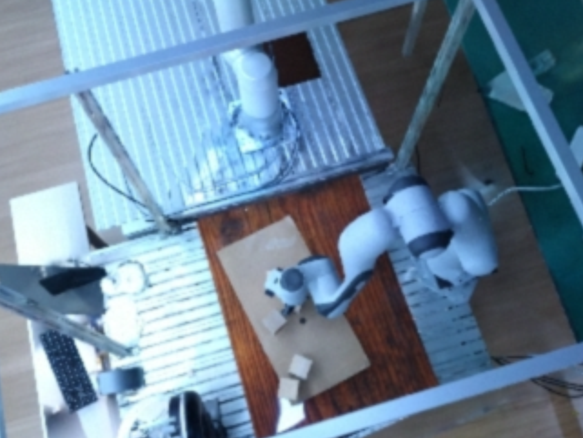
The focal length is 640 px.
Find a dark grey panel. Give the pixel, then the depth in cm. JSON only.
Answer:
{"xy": [79, 300], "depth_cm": 218.5}

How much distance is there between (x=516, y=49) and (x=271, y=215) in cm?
118.1

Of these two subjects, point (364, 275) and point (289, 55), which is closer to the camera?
point (364, 275)

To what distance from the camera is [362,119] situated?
2322 mm

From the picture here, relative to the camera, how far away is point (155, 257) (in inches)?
88.36

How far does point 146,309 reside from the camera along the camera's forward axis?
2.198 m

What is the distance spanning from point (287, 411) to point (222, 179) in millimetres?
811

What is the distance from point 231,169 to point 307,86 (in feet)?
1.418

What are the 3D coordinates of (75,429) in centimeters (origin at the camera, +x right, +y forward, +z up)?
(-70.3, 208.2, -68.2)

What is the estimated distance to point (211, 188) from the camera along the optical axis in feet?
7.367

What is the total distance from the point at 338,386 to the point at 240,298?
42.9cm

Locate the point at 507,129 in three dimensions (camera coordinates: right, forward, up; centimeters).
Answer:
(79.5, 239.0, 33.1)

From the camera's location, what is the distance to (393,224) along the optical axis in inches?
63.22

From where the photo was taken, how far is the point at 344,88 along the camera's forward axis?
7.793 ft

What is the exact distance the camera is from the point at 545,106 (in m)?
1.229

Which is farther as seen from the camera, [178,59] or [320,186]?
[320,186]

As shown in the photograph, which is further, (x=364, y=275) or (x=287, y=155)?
(x=287, y=155)

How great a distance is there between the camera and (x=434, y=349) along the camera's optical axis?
2.137m

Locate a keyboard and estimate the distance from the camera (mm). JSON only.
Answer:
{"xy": [62, 346], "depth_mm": 2151}
